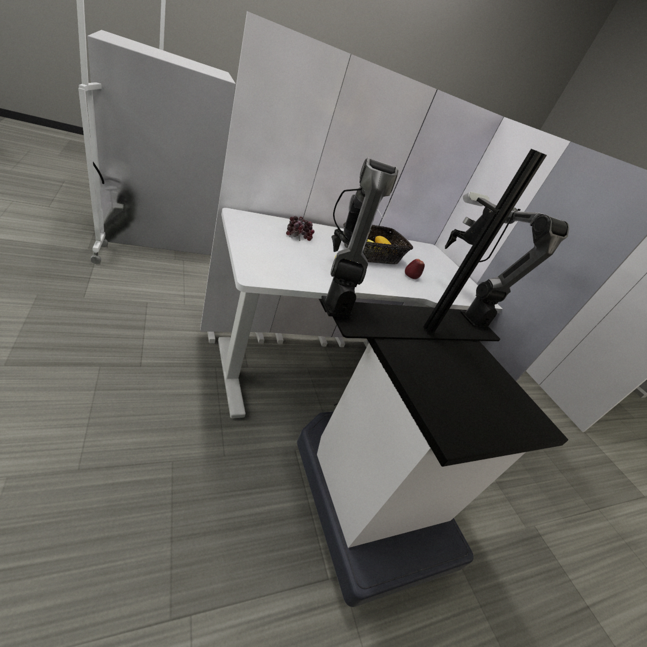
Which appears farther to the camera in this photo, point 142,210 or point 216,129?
point 142,210

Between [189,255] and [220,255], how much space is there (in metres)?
0.992

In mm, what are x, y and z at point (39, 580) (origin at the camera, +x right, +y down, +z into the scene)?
(-798, 722, 1022)

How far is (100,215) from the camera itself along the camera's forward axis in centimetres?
218.9

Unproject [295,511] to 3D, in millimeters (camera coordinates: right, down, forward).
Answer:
(-106, 721, 1394)

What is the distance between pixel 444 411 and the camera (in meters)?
0.953

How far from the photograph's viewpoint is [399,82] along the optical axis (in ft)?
4.754

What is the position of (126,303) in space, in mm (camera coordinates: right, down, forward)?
(-1080, -109, 1991)

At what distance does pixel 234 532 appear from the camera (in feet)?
4.175

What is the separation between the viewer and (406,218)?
1.873 m

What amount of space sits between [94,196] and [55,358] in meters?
0.969

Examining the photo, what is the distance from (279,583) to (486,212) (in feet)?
4.883

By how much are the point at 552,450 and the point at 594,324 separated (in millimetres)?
866

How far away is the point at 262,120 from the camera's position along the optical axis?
1393 millimetres

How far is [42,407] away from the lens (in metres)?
1.406

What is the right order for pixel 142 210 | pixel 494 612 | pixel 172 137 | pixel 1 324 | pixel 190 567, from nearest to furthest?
pixel 190 567 → pixel 494 612 → pixel 1 324 → pixel 172 137 → pixel 142 210

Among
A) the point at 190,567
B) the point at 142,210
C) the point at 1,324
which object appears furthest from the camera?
the point at 142,210

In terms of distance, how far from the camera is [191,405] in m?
1.617

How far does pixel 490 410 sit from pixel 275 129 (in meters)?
1.270

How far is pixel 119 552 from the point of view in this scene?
1128 millimetres

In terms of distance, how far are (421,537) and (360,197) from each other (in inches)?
47.73

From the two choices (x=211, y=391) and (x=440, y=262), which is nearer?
(x=211, y=391)

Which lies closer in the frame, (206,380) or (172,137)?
(206,380)
